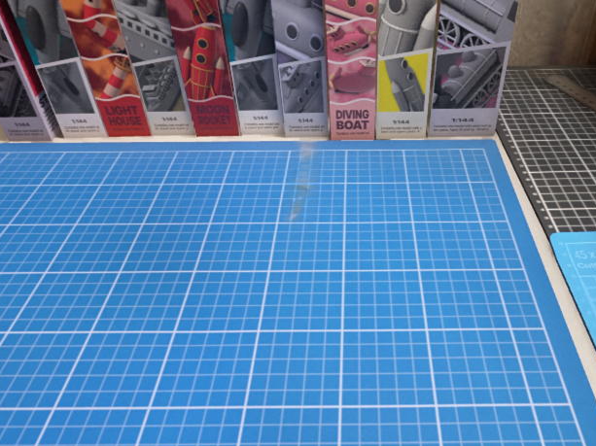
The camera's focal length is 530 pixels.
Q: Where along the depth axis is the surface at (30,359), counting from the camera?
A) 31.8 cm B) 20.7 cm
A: A)
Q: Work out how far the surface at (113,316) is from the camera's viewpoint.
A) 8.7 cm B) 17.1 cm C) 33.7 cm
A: C)
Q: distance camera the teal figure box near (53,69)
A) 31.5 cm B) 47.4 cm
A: B)
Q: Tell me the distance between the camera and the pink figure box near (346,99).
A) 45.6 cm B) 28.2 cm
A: A)
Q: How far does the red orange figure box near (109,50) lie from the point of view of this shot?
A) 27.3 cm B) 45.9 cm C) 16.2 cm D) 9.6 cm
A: B)
